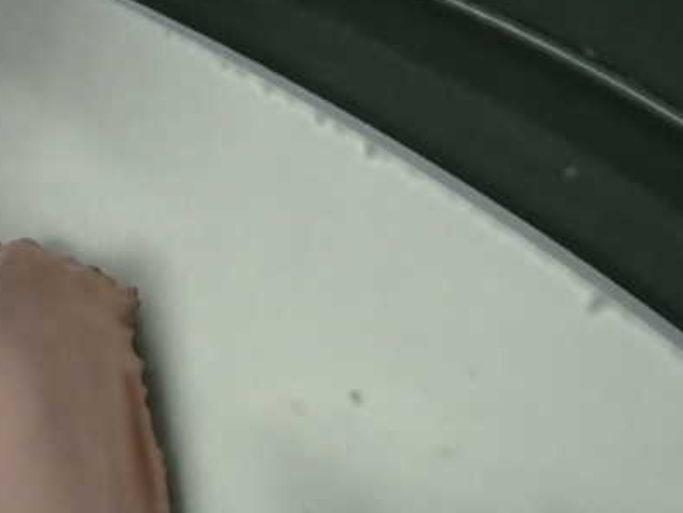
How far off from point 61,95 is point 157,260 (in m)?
0.05

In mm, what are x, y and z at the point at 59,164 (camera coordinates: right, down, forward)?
(-71, -24, 161)

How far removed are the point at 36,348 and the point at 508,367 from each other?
87 millimetres

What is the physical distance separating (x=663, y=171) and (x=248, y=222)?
78 mm

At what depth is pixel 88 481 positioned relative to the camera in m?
0.13

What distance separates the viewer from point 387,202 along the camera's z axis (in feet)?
0.37

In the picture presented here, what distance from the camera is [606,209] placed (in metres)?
0.12

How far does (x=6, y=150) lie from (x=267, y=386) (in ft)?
0.35

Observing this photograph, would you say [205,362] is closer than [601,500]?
No

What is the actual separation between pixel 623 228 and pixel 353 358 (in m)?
0.06

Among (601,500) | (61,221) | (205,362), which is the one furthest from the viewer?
(61,221)

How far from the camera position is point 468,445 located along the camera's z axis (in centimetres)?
11.0

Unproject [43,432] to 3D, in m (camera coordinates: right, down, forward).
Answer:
(-0.058, 0.035, 0.121)

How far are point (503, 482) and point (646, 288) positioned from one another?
43 mm

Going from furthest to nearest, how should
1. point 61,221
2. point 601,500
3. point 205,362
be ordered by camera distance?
point 61,221 > point 205,362 > point 601,500

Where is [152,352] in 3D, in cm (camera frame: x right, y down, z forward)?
(-4.3, 2.2, 14.9)

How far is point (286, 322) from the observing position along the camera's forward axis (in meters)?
0.13

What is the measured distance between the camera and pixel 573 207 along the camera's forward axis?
0.12 m

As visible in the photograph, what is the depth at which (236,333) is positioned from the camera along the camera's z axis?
0.442 ft

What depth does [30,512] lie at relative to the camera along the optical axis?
0.12m

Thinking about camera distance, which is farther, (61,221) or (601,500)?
(61,221)

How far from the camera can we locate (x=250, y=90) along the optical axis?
0.13 metres
